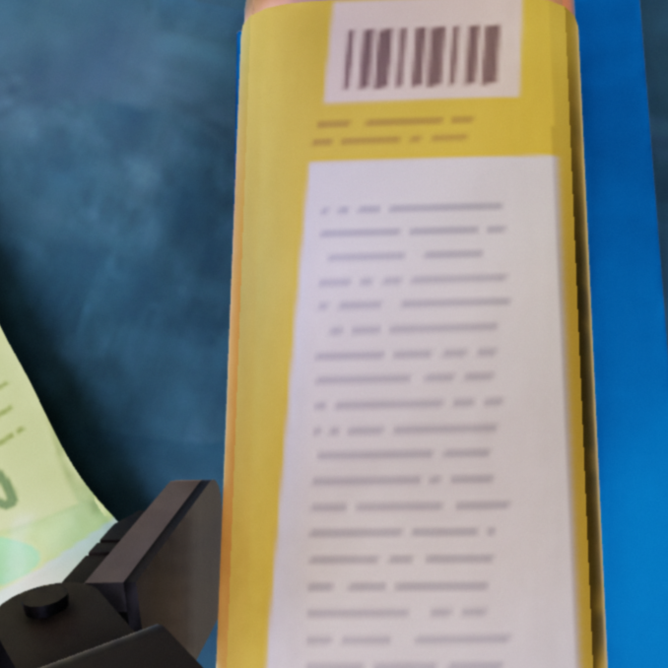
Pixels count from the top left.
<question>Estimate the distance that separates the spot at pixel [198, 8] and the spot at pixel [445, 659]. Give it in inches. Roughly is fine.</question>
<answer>8 in</answer>
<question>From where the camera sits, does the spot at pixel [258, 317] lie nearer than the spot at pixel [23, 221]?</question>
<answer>Yes</answer>
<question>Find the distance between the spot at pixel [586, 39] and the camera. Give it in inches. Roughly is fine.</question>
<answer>8 in</answer>
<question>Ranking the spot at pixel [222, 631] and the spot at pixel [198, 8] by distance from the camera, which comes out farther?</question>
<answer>The spot at pixel [198, 8]</answer>
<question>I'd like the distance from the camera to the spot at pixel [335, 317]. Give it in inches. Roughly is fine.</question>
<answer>5 in</answer>
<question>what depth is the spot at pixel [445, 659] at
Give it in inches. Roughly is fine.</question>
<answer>5 in</answer>
